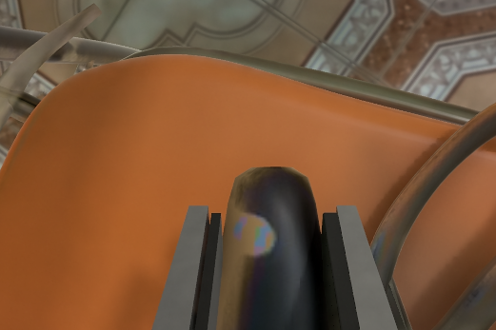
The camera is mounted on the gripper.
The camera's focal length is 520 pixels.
Test item: indicate whether the curved beige strip at x=19, y=80 is located left or right of the gripper.
Left
23 centimetres forward along the gripper axis — would that still leave it short of the curved beige strip at x=19, y=80? (yes/no)
No
